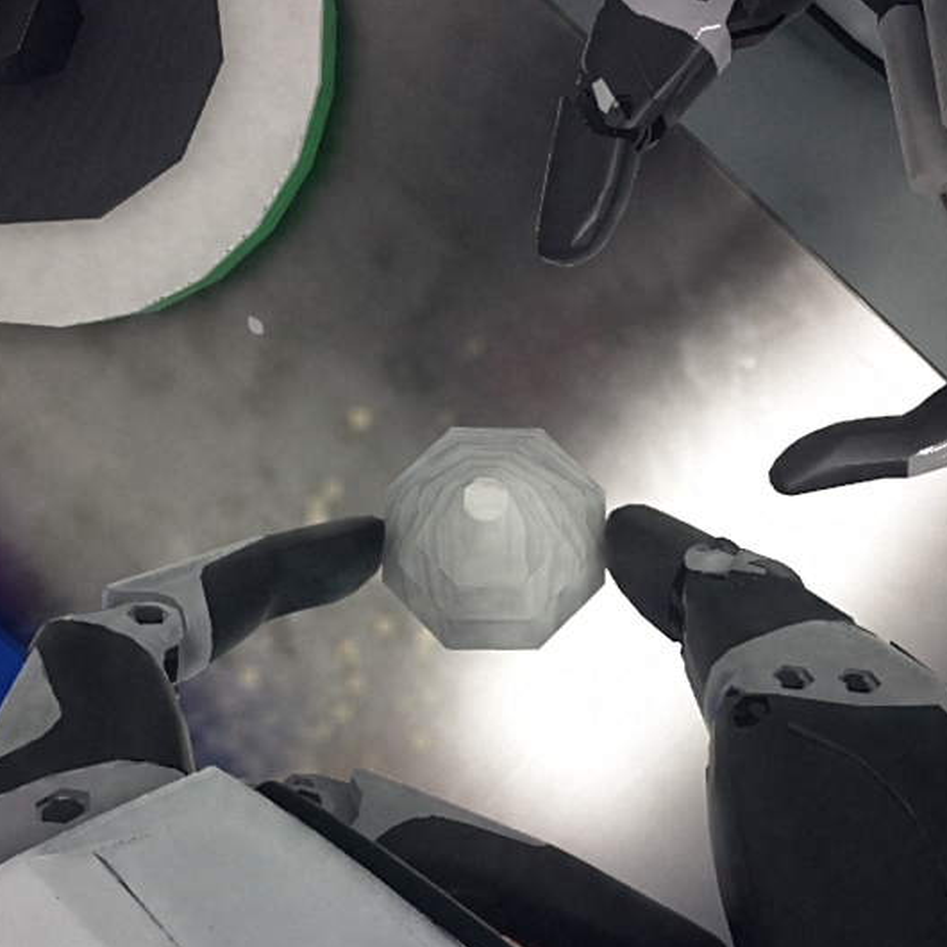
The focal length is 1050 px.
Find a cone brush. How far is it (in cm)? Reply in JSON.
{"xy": [472, 554], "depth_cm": 12.4}
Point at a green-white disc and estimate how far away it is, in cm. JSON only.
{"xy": [161, 231], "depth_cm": 25.0}
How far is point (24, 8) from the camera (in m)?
0.219
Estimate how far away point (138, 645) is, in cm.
10.8
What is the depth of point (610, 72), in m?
0.165
